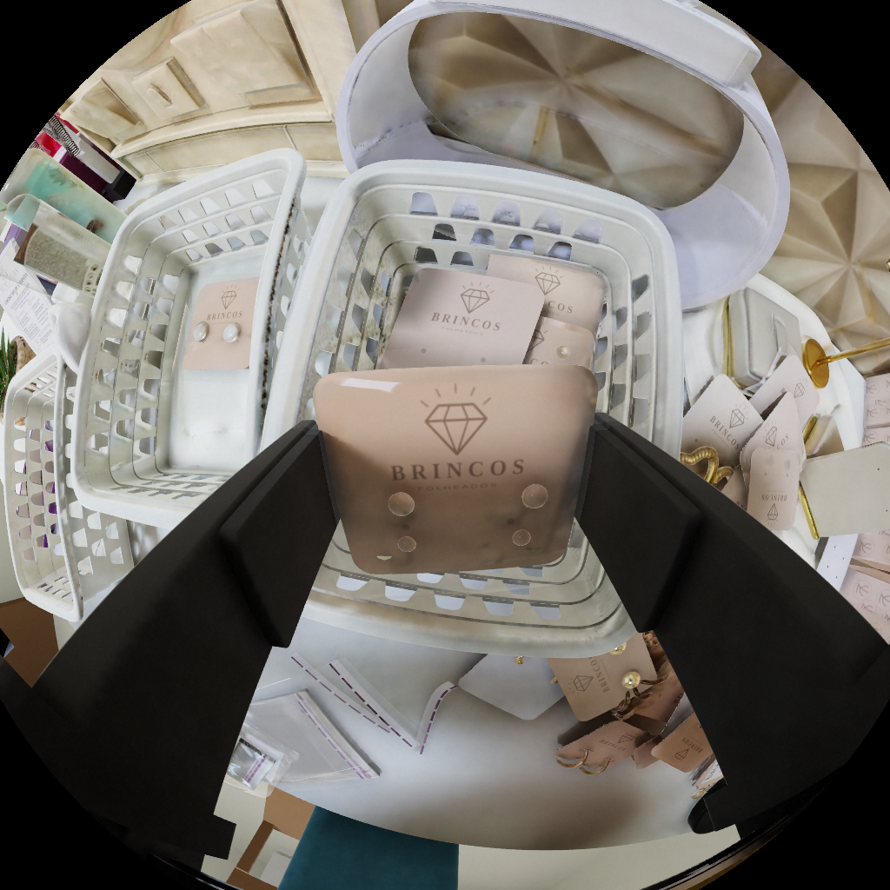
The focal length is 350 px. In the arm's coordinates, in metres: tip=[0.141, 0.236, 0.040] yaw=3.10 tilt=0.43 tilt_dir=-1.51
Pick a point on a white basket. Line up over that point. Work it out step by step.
White basket: pixel (206, 448)
Spot straight below the gripper: (457, 463)
Offset right in the image ≈ -0.131 m
Offset up in the image ≈ 0.011 m
Image right, in the arm's axes = (cos(yaw), sin(yaw)) = (cos(3.10), sin(3.10)) = (-0.999, 0.042)
Image up, in the arm's axes = (-sin(yaw), cos(yaw)) = (-0.042, -0.999)
Move = offset right × image right + offset up × image up = -0.131 × (-0.999, 0.042) + 0.011 × (-0.042, -0.999) = (0.130, -0.016) m
Goal = tip + move = (0.141, 0.236) + (0.130, -0.016) = (0.271, 0.220) m
Distance to move = √(0.130² + (-0.016)²) = 0.131 m
Already lined up (within 0.02 m)? 0.131 ≥ 0.02, so no
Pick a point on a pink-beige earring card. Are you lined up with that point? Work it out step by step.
Pink-beige earring card: pixel (776, 480)
Spot straight below the gripper: (457, 463)
Offset right in the image ≈ 0.164 m
Offset up in the image ≈ -0.015 m
Image right, in the arm's axes = (cos(yaw), sin(yaw)) = (cos(3.10), sin(3.10)) = (-0.999, 0.042)
Image up, in the arm's axes = (-sin(yaw), cos(yaw)) = (-0.042, -0.999)
Move = offset right × image right + offset up × image up = 0.164 × (-0.999, 0.042) + (-0.015) × (-0.042, -0.999) = (-0.163, 0.022) m
Goal = tip + move = (0.141, 0.236) + (-0.163, 0.022) = (-0.022, 0.258) m
Distance to move = √((-0.163)² + 0.022²) = 0.164 m
Lined up (within 0.02 m)? 0.164 ≥ 0.02, so no
